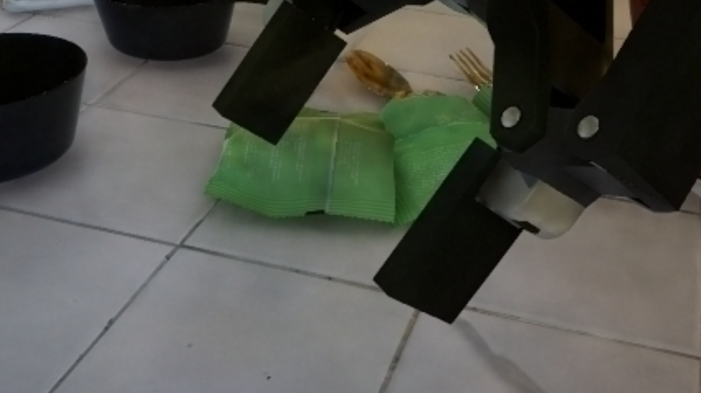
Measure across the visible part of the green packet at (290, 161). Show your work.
True size ≈ 8.3 cm
Endpoints: (220, 159), (393, 166)
Size in pixels = sqrt((393 - 220)^2 + (166 - 159)^2) = 173 px
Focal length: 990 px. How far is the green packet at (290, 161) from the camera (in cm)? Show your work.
Distance from the camera = focal length * true size / size in pixels = 990 * 8.3 / 173 = 47.5 cm
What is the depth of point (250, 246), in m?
0.443
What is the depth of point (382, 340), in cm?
38.8
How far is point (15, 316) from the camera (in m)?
0.394
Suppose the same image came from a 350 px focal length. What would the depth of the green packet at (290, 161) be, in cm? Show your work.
Distance from the camera = focal length * true size / size in pixels = 350 * 8.3 / 173 = 16.8 cm
